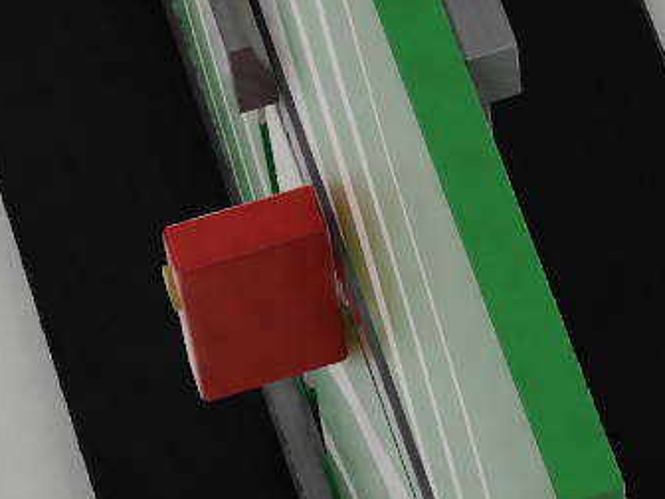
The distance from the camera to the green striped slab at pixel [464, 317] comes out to twenty-two inches.
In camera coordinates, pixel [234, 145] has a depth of thirty-two inches.
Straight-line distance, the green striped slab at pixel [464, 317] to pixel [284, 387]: ten inches.
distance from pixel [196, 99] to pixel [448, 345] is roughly eleven inches
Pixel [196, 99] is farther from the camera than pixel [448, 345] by eleven inches.
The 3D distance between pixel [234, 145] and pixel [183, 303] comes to five inches.
